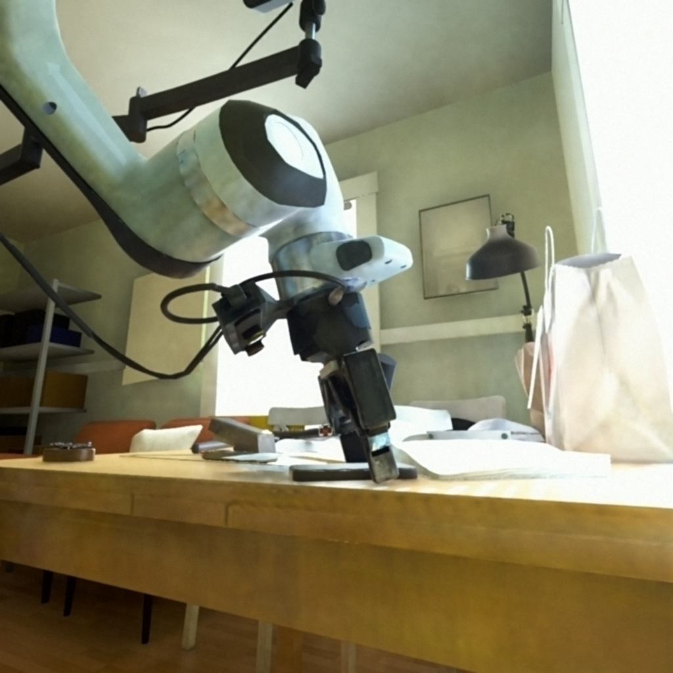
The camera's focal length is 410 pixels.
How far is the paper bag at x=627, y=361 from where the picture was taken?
0.559 meters
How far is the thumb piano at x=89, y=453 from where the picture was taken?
0.592 meters
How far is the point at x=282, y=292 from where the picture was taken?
0.377 meters
